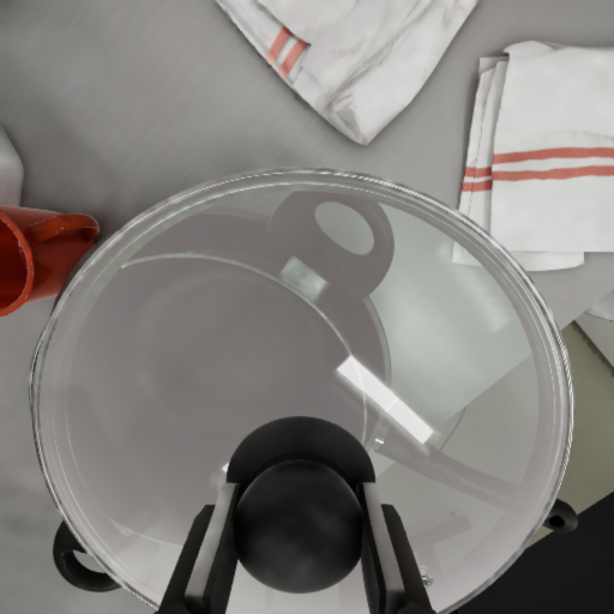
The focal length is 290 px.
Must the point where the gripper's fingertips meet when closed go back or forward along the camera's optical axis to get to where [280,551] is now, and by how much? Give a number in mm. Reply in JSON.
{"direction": "back", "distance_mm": 24}

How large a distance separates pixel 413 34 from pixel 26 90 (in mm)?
337

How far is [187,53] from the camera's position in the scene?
10.00 inches

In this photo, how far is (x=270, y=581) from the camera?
0.310 feet

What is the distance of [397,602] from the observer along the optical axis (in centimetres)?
7.5

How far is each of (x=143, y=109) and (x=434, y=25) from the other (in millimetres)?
258

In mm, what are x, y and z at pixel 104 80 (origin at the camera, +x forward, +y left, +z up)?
(259, 178, 200)

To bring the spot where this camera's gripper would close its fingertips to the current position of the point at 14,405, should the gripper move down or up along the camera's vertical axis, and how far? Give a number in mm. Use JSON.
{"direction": "down", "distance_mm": 40}

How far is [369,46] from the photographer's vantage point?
0.740 ft

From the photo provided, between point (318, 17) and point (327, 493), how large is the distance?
31.6 centimetres

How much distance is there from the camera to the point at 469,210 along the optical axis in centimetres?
27.9

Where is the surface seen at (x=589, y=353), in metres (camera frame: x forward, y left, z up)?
(1.303, -1.255, -0.205)

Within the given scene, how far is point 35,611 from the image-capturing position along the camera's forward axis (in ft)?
1.365

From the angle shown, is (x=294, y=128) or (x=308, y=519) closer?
(x=308, y=519)

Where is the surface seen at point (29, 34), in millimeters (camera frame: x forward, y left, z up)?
(251, 237, 233)

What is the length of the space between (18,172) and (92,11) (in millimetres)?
154

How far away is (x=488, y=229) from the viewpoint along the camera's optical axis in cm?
28.3

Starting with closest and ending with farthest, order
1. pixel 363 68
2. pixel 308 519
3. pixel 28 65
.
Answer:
pixel 308 519 < pixel 363 68 < pixel 28 65

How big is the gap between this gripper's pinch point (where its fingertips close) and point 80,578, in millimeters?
275

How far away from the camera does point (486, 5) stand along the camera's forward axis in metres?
0.246

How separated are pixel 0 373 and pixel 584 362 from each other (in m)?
1.876

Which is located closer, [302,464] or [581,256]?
[302,464]

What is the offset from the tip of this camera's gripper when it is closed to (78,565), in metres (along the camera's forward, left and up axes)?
(0.136, 0.192, -0.146)

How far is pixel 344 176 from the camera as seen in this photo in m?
0.111

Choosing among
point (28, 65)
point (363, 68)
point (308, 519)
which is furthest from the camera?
point (28, 65)

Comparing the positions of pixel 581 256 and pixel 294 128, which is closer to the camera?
pixel 294 128

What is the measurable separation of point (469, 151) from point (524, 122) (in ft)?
0.150
